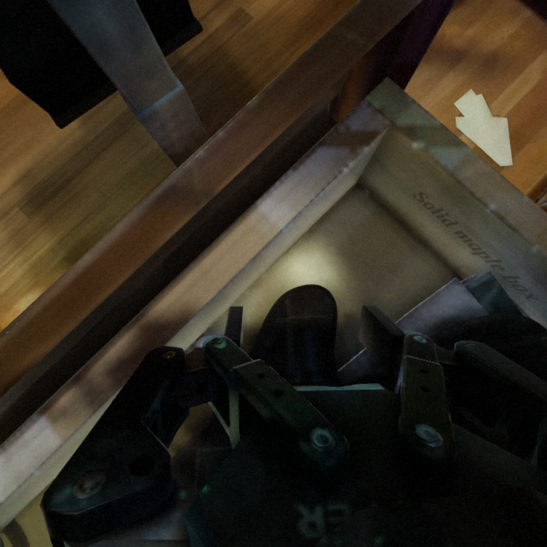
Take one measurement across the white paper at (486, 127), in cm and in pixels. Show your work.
Physical size ≈ 21.0 cm
Edges: (458, 99), (510, 150)
Apparent size = √((510 − 458)² + (150 − 99)²) = 73 px
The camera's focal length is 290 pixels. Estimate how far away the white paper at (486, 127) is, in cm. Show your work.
Distance = focal length × physical size / apparent size = 290 × 21.0 / 73 = 83.4 cm
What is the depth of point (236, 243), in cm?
13.7
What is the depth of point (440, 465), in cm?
6.3
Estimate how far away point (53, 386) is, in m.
0.154
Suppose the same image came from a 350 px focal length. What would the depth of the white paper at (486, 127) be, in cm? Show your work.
Distance = focal length × physical size / apparent size = 350 × 21.0 / 73 = 100.7 cm
